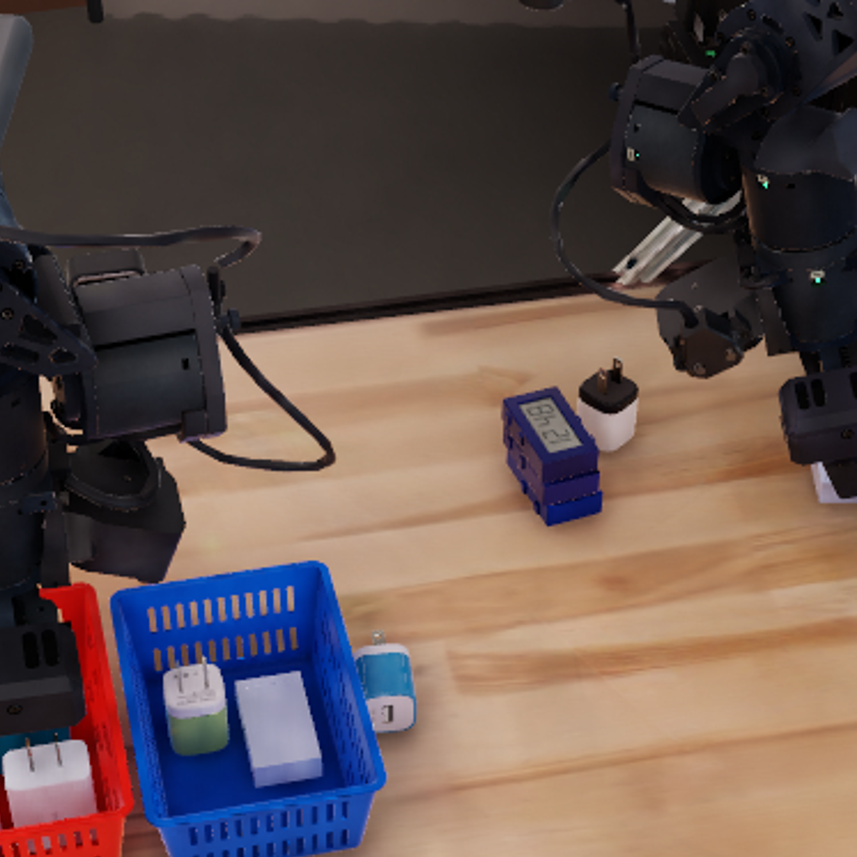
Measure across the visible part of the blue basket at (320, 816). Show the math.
True span ≈ 11.0 cm
Edge pixels: (131, 737), (365, 697)
Span in the image = √((365 − 131)² + (737 − 697)²) = 237 px
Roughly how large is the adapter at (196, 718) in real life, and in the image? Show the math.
True span ≈ 4.3 cm
Edge pixels: (190, 666), (201, 753)
Span in the image = √((201 − 190)² + (753 − 666)²) = 88 px
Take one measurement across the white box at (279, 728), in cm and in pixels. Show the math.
True span ≈ 3.4 cm
Edge pixels: (243, 736), (312, 721)
Span in the image = √((312 − 243)² + (736 − 721)²) = 71 px
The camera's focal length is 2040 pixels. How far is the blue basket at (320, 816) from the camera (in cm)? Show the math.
Depth = focal length × true span / span in the image = 2040 × 11.0 / 237 = 94.7 cm
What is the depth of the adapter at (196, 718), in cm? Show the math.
Depth = focal length × true span / span in the image = 2040 × 4.3 / 88 = 99.7 cm
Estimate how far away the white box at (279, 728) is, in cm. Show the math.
Depth = focal length × true span / span in the image = 2040 × 3.4 / 71 = 97.7 cm
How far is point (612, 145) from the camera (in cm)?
106.8
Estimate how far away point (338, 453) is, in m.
1.165
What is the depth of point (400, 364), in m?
1.224
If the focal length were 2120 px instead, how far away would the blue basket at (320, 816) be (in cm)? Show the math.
Depth = focal length × true span / span in the image = 2120 × 11.0 / 237 = 98.4 cm
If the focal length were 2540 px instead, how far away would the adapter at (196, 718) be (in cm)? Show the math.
Depth = focal length × true span / span in the image = 2540 × 4.3 / 88 = 124.1 cm
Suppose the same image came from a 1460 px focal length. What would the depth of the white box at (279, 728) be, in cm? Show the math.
Depth = focal length × true span / span in the image = 1460 × 3.4 / 71 = 69.9 cm
